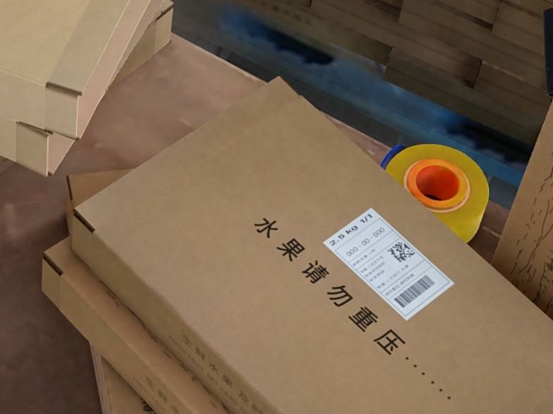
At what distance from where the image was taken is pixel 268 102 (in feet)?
6.923

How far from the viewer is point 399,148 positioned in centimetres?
231.4

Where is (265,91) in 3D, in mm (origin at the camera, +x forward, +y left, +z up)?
(2118, 13, 133)

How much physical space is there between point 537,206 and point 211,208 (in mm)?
356

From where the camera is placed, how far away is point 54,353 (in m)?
2.141

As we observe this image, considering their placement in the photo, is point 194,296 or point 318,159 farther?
point 318,159

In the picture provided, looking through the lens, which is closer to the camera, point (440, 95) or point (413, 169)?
point (413, 169)

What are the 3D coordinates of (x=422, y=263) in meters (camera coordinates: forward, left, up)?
(2.003, -0.160, -0.062)

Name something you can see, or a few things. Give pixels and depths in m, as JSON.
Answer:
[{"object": "flat cardboard box", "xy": [418, 330], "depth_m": 1.951}]

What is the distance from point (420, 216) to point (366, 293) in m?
0.125

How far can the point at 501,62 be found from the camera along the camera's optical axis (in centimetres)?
306.1

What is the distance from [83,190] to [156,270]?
27.0 centimetres

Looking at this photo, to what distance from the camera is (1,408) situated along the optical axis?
2.091 m

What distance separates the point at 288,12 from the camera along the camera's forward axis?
10.680 ft

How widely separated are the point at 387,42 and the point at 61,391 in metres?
1.247

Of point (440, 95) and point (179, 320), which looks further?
point (440, 95)

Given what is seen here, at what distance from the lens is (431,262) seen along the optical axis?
2005 millimetres

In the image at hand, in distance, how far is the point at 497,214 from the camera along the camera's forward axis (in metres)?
2.337
